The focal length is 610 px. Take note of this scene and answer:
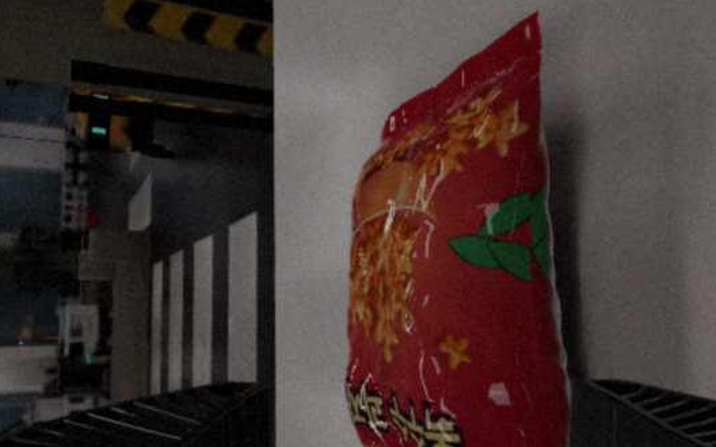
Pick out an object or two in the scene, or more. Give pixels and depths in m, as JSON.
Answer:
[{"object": "red snack bag", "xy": [419, 382], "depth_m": 0.245}]

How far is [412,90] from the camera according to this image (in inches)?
14.95

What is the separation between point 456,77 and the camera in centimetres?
27.2

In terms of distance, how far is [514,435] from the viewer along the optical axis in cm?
21.4

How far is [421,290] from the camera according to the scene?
0.238m

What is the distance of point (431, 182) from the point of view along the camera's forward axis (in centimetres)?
24.3

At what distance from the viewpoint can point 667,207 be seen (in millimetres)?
215

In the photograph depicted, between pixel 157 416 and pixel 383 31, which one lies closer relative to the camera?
pixel 157 416

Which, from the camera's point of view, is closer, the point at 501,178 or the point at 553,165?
the point at 501,178

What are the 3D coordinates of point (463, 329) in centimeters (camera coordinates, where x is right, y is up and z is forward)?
(4.0, -4.0, 22.4)

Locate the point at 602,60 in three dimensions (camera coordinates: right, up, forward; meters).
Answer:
(0.100, 0.067, 0.247)

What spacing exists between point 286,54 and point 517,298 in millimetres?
438

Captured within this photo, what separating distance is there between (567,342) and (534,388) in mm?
49

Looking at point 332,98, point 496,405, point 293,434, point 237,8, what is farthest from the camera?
point 237,8

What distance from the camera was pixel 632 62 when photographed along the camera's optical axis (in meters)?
0.233

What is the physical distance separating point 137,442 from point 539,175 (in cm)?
17.9

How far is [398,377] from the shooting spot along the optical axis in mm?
268

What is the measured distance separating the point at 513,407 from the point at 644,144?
110mm
